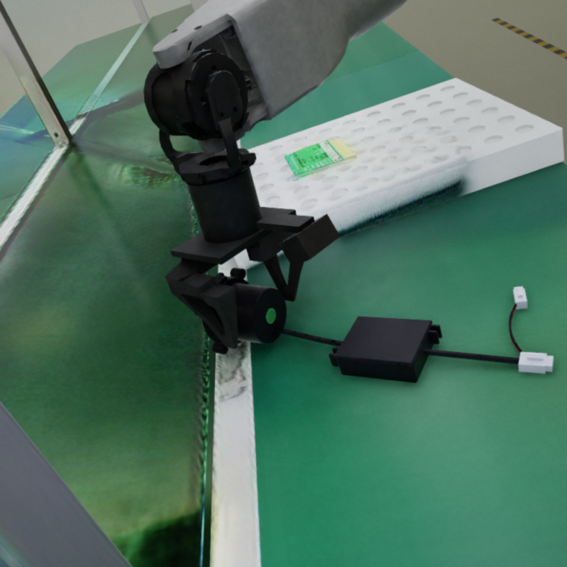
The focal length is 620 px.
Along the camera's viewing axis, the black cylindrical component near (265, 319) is 0.596 metres out.
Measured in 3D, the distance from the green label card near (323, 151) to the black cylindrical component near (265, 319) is 0.378 metres.
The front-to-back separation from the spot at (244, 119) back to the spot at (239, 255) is 0.237 metres.
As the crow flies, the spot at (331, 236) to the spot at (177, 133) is 0.157 metres.
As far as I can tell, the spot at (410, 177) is 0.745 metres from the camera.
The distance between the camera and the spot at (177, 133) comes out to 0.533 metres.
